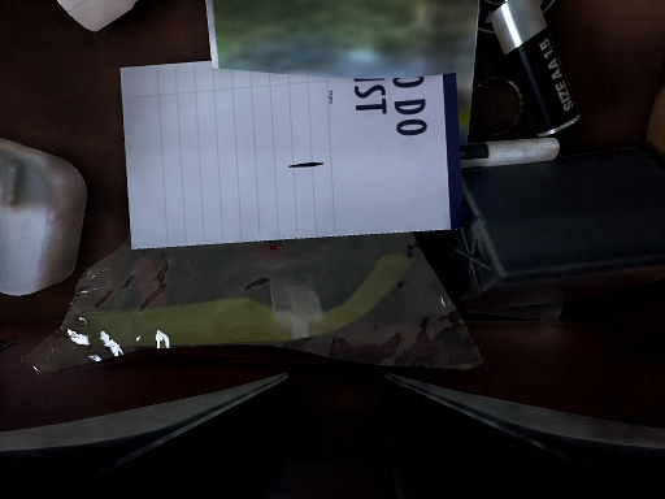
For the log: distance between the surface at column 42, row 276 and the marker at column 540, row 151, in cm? Approximately 20.3 centimetres
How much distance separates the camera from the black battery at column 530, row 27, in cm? Approximately 10.1 centimetres
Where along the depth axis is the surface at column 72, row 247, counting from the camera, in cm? Approximately 12.8 centimetres
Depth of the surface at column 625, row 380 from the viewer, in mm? Approximately 102 millimetres
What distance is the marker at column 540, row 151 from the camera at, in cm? Approximately 11.3 centimetres
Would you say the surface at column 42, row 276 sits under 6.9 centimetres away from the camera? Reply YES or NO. NO
